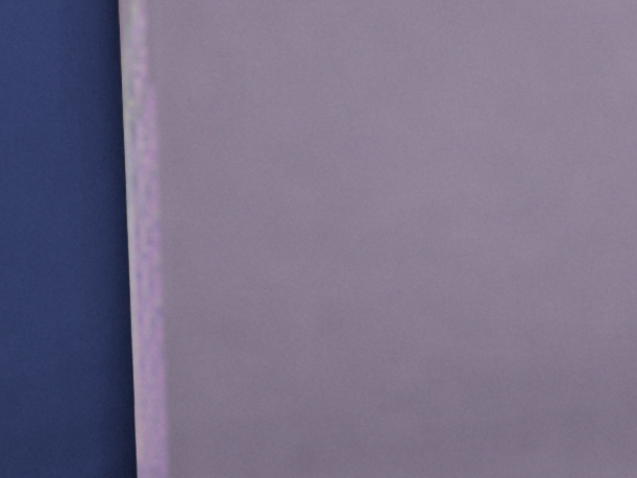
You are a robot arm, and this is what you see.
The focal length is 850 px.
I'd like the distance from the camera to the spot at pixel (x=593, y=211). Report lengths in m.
0.085
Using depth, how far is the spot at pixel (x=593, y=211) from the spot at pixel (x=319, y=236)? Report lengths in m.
0.028
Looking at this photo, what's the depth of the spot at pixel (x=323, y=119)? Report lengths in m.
0.087
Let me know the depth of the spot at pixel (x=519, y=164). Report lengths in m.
0.085
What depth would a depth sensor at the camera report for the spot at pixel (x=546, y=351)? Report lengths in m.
0.087
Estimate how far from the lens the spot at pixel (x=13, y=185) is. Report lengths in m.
0.104
